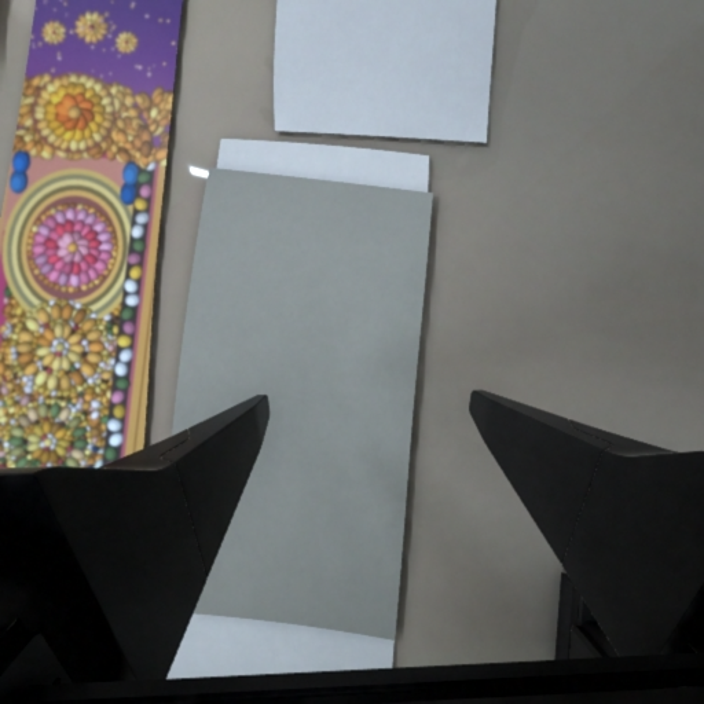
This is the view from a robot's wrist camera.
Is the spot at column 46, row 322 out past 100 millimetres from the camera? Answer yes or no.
yes

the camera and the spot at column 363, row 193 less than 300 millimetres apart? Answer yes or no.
yes

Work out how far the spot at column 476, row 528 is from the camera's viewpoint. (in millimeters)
153 millimetres from the camera.

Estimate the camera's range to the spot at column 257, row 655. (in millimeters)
148 millimetres.

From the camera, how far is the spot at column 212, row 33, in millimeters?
Its depth is about 159 millimetres.

